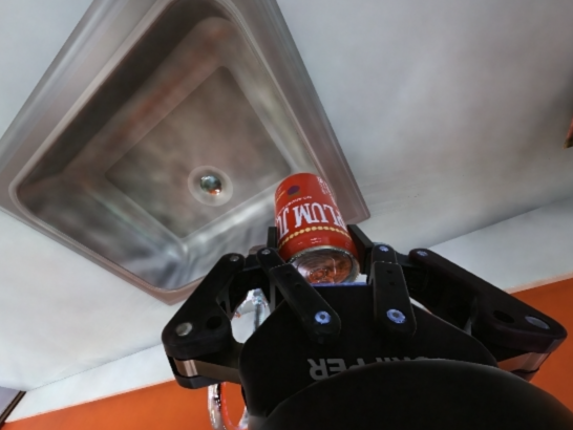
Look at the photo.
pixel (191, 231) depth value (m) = 0.479
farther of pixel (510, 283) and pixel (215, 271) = pixel (510, 283)
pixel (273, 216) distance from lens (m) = 0.423
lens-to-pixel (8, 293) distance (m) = 0.408
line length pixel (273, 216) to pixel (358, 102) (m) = 0.245
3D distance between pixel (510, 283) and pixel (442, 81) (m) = 0.275
